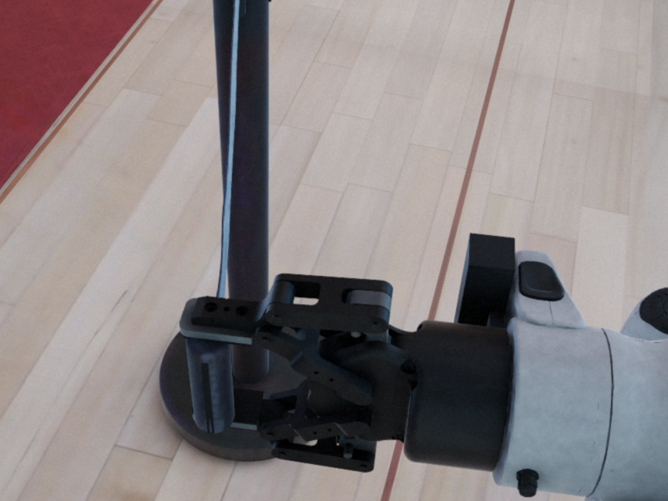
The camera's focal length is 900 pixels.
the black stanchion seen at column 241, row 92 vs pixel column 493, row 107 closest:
black stanchion seen at column 241, row 92
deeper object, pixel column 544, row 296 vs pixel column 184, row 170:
pixel column 184, row 170
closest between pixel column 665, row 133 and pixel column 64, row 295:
pixel column 64, row 295
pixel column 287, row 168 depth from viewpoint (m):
2.02
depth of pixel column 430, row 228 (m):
1.90
